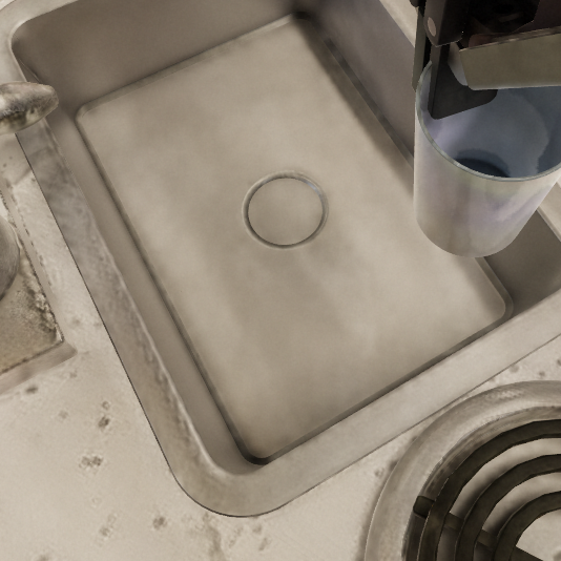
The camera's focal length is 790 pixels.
From where this photo was taken, how far away is the point at column 214, row 493 (inches)?
Answer: Roughly 11.2 inches
Is the gap between the camera and the tap lever located at column 13, row 100 smaller than 7 inches?
Answer: No
Determine whether the point at column 473, row 399 or the point at column 78, row 69 is closer to the camera.
Answer: The point at column 473, row 399
The tap lever located at column 13, row 100 to the point at column 214, row 493, how far (inches)?
Answer: Roughly 6.4 inches
If I'm looking through this camera, how far away is the point at column 61, row 18 (inches)?
Answer: Roughly 14.3 inches
Give the depth of the point at column 128, row 371 relative to the camera. In inches, please.
Answer: Roughly 11.8 inches
